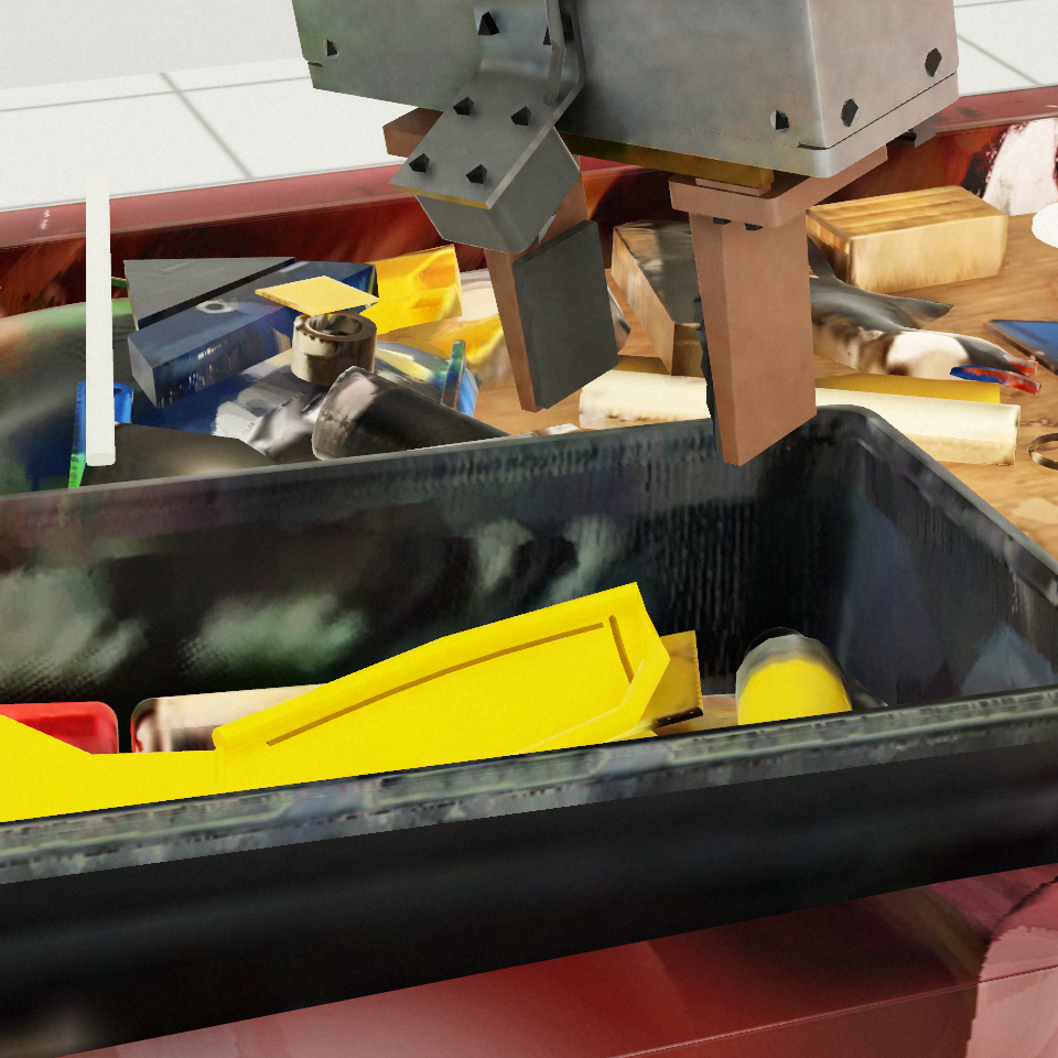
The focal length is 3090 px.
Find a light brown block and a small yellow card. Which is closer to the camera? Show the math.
Light brown block: pixel (857, 244), depth ≈ 101.1 cm
Small yellow card: pixel (302, 300), depth ≈ 89.5 cm
Compare the depths: 89.5 < 101.1
Closer: small yellow card
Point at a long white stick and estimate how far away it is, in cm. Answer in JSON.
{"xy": [96, 209], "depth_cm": 99.1}
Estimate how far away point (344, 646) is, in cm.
72.9
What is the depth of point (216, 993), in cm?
60.0
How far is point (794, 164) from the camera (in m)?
0.59
